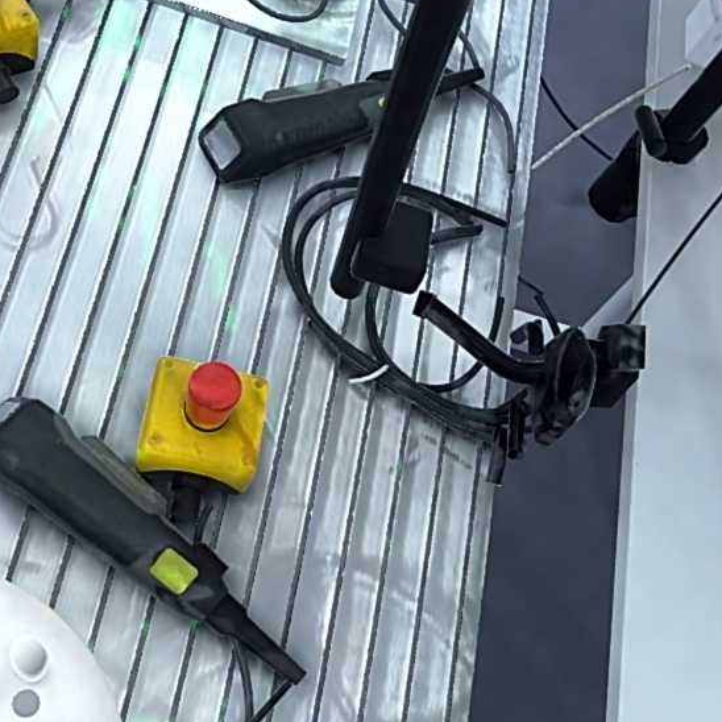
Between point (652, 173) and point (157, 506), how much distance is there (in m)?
0.454

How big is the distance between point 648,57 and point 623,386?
1.086 ft

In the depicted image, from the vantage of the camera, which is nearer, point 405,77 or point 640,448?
point 405,77

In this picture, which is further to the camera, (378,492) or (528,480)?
(528,480)

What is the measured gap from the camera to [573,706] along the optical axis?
156.3 centimetres

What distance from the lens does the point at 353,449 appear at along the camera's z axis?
2.619ft

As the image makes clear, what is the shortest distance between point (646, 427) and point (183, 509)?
0.317m

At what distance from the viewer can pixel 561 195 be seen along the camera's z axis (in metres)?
1.984

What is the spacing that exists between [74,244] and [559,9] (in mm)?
1627

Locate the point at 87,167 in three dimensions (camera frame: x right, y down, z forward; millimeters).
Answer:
(-206, -145, 840)

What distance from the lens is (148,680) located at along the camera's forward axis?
0.688 meters

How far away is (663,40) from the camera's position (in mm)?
923

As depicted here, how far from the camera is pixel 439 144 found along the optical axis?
948 millimetres

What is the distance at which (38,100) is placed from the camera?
0.854 meters

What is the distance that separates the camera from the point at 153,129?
0.872 meters

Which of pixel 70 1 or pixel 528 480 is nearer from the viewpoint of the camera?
pixel 70 1

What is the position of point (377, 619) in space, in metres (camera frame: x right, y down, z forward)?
(0.011, 0.179, 0.752)

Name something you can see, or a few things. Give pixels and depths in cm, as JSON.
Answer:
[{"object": "black handheld controller", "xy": [90, 480], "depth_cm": 69.5}]
